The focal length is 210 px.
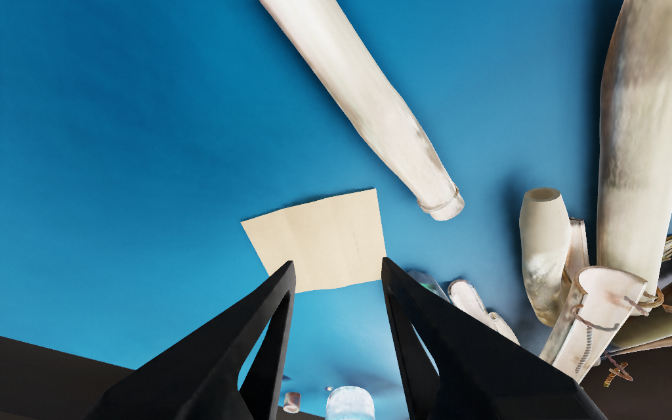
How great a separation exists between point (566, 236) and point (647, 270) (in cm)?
7.6

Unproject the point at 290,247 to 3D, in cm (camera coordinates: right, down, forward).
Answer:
(-3.5, 2.9, 16.5)

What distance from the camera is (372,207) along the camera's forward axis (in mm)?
147

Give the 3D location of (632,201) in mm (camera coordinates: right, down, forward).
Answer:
(170, -5, 122)

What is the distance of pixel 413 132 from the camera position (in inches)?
4.00

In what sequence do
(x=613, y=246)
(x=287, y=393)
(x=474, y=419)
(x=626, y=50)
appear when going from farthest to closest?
(x=287, y=393)
(x=613, y=246)
(x=626, y=50)
(x=474, y=419)

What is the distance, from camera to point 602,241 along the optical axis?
0.15m

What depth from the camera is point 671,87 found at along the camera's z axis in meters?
0.09

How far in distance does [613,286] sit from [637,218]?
5.8 cm

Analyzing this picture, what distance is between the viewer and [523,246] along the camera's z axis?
0.15m

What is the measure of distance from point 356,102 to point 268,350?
0.11m

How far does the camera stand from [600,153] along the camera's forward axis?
0.12 m

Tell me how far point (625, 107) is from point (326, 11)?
5.79 inches

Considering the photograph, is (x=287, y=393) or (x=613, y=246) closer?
(x=613, y=246)

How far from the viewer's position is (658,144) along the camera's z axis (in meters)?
0.10

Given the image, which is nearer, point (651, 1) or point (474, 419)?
point (474, 419)

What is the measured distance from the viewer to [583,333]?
0.589 ft

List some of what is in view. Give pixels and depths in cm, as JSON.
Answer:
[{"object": "thin beige sheet", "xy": [283, 237], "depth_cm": 16.0}, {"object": "pale bamboo stick", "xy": [404, 138], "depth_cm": 10.1}]
